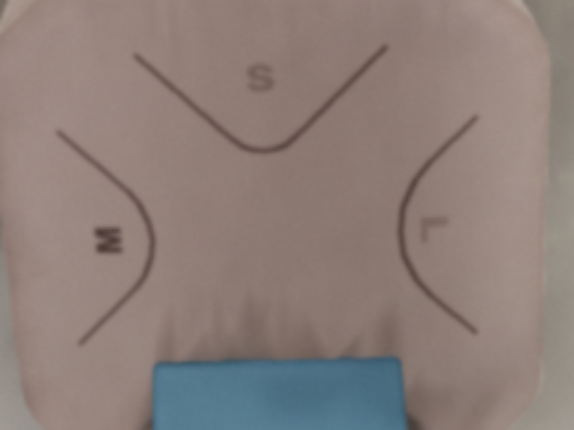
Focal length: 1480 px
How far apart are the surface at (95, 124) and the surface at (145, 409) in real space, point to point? Approx. 1.3 inches
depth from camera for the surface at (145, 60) Approx. 5.8 inches
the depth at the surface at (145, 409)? Approx. 6.4 inches
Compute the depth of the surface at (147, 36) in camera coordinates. Approx. 5.8 inches
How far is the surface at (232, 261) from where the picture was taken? Approx. 6.1 inches
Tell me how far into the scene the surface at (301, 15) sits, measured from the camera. Approx. 5.7 inches
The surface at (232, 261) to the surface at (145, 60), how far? Approx. 0.9 inches
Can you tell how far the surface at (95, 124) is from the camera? Approx. 5.9 inches
